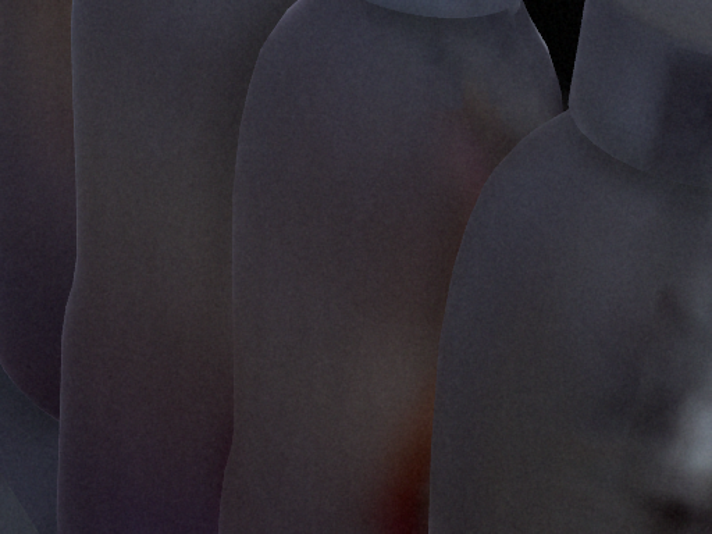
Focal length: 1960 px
Need depth of point x=686, y=313 from the camera. Reply in plain English. It's about 25.2 cm away.
I want to know how far point x=509, y=341 is from point x=25, y=192. Reply in plain English. roughly 20.6 cm
need distance point x=498, y=524 to point x=60, y=135
Reply in plain English. Roughly 19.0 cm in a straight line.
Estimate the camera's range to point x=25, y=192. Reply in plain English. Roughly 44.3 cm from the viewpoint.
Distance from camera to point x=124, y=93 minus distance to point x=509, y=341: what is it? Reply in plain English. It's 9.5 cm deeper.
closer one? point x=552, y=95 / point x=60, y=135
Reply in plain English. Going with point x=552, y=95.
What's the length of the vector from point x=686, y=313 to point x=552, y=95? Reply in plain English. 7.4 cm
